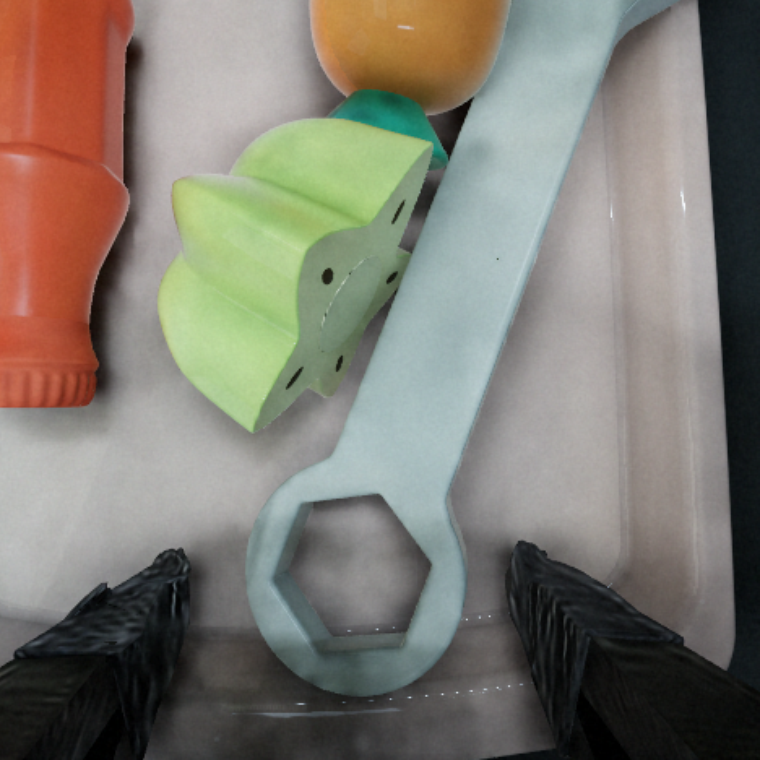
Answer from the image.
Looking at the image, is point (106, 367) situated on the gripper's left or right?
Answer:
Left
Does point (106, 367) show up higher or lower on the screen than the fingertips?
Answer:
Higher
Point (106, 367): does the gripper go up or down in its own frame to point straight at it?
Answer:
Up
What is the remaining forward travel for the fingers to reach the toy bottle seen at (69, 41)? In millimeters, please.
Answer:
27 millimetres
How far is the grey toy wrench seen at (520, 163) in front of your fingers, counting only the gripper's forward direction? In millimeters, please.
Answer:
24 millimetres
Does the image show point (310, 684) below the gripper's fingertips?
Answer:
Yes
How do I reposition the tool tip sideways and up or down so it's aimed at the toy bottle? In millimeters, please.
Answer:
Left: 45 millimetres, then up: 85 millimetres
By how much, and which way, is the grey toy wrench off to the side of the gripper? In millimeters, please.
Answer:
Right: 29 millimetres
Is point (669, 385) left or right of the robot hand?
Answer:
Right
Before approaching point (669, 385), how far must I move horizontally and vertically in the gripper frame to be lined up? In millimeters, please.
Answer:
Right: 57 millimetres, then up: 30 millimetres
